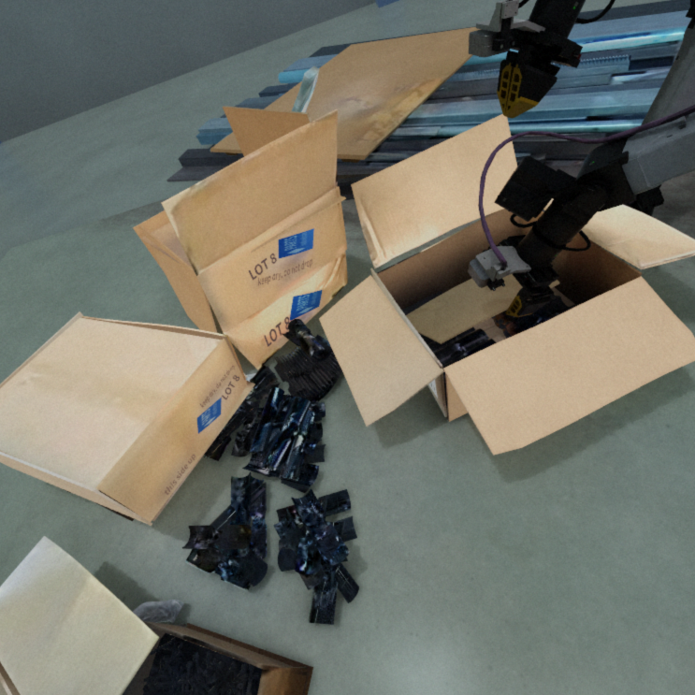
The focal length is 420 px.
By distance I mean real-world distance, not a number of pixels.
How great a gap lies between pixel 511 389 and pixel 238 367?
0.433 metres

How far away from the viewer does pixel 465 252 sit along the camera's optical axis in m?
0.815

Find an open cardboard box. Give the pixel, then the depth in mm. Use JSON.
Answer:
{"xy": [385, 375], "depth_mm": 647}

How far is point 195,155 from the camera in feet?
5.701

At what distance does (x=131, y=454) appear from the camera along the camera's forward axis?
551 millimetres

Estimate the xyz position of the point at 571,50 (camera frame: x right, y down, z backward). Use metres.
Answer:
(0.284, -0.377, -0.537)

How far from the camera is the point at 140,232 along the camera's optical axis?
0.910 metres

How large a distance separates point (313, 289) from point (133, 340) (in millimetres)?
350

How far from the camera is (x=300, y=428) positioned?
0.701m

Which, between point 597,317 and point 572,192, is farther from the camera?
point 597,317

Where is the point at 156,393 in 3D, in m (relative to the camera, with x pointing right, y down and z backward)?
(-0.283, 0.068, -0.613)

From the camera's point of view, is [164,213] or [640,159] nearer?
[640,159]

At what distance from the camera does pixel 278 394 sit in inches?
28.65

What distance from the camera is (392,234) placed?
773 mm

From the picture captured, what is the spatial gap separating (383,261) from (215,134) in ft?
4.522

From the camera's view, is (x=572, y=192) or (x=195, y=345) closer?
(x=572, y=192)

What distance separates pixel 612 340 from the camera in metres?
0.571

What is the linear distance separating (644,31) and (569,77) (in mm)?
310
